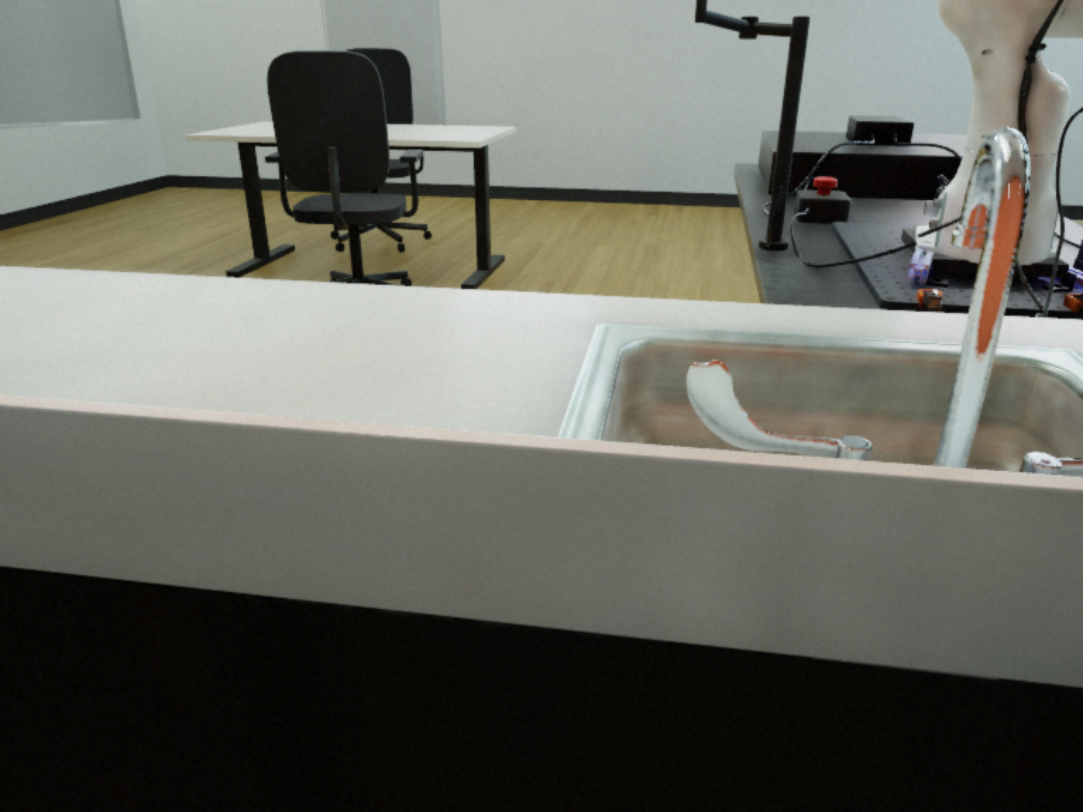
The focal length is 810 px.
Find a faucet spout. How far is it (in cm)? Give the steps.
Pixel: (997, 237)
Edge pixels: (935, 463), (1011, 128)
Size in pixels = sqrt((1011 - 935)^2 + (463 - 128)^2) = 344 px
Real size ≈ 18.2 cm
Distance = focal length * real size / size in pixels = 810 * 18.2 / 344 = 42.9 cm
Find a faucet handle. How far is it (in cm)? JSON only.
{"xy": [721, 410], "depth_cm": 48.8}
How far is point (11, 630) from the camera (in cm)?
50.1
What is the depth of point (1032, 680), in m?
0.39
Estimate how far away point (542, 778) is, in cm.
47.5
